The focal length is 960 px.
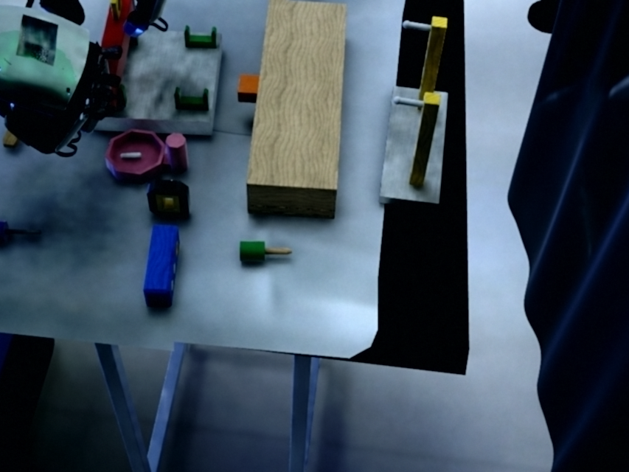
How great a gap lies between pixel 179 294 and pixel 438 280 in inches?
9.38

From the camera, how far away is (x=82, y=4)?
1.092 m

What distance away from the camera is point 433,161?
95.6 centimetres

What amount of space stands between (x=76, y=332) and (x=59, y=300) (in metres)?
0.038

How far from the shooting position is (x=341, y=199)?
0.940m

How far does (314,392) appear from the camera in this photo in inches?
62.31

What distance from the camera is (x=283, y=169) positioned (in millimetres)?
899

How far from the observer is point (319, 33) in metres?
1.008

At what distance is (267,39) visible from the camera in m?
1.000

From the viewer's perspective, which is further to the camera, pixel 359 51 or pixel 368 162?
pixel 359 51

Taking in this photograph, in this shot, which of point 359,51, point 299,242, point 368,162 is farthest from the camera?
point 359,51

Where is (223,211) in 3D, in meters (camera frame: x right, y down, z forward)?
(-0.088, -0.024, 0.927)

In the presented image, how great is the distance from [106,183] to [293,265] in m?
0.206

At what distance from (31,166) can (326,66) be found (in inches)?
12.27

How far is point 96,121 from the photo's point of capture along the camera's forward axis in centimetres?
89.4

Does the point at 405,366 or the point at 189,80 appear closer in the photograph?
the point at 405,366

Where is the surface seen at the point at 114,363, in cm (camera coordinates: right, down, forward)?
(-23.6, 15.1, 113.3)
